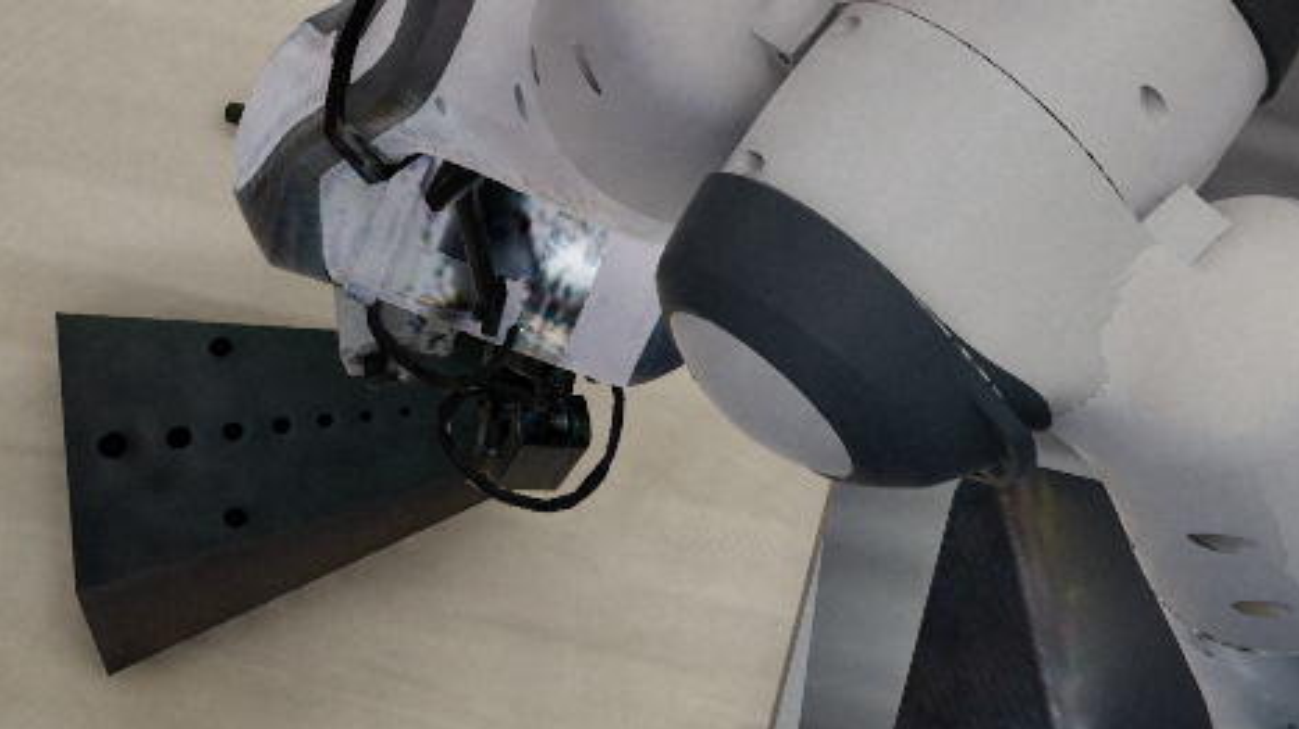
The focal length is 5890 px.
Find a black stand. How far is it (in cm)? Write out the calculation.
Location: (254, 432)
Endpoints: (192, 320), (299, 586)
Span in pixels = √((299 − 192)² + (586 − 320)²) = 287 px
Actual span ≈ 11.8 cm
Depth = focal length × actual span / span in pixels = 5890 × 11.8 / 287 = 242.2 cm
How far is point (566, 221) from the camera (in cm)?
200.7
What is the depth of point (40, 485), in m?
2.385
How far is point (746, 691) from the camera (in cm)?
235.0
